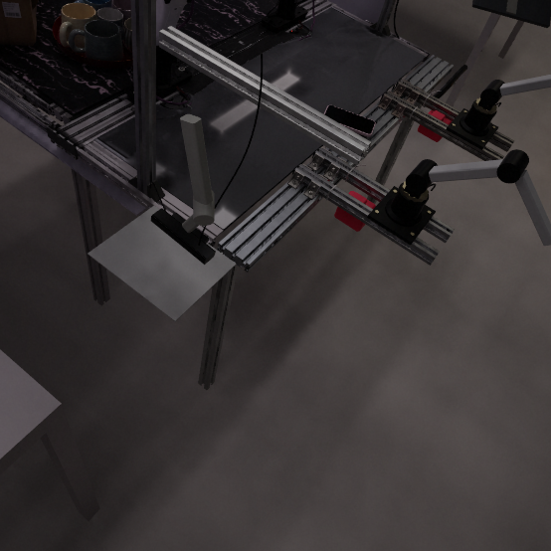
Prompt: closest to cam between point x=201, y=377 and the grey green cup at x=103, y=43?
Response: The grey green cup at x=103, y=43.

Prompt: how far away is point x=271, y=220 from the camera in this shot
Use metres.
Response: 1.23 m.

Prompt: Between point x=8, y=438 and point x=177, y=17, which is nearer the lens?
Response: Point x=8, y=438.

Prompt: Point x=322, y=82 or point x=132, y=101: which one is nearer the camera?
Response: Point x=132, y=101.

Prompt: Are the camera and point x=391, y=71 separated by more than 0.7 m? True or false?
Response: True.

